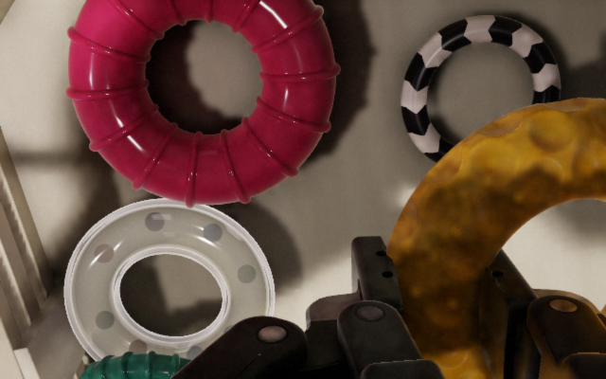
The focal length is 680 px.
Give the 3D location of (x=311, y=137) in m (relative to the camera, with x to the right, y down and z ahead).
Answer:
(0.003, -0.018, 0.241)

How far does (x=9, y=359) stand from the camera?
0.24m

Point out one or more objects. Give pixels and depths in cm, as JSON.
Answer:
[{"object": "pinkish-red ring", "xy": [106, 38], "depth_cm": 22.4}]

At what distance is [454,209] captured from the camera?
0.475ft

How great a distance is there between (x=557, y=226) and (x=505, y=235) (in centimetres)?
15.1

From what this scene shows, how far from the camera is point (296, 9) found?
22.5cm

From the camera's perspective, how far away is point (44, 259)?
0.28 m

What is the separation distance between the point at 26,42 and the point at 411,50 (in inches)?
5.60

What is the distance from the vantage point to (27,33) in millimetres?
249

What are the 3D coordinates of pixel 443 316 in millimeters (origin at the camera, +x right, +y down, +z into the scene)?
(31, 28, 149)

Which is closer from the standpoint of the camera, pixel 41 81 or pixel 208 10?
pixel 208 10

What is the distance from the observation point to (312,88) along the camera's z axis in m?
0.23

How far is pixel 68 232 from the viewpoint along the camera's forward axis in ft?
0.91

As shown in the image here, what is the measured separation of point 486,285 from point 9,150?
19.6 centimetres

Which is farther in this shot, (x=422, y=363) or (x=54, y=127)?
(x=54, y=127)

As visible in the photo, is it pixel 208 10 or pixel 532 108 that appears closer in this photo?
pixel 532 108

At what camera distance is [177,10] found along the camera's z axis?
0.22 meters

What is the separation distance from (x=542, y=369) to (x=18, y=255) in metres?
0.20
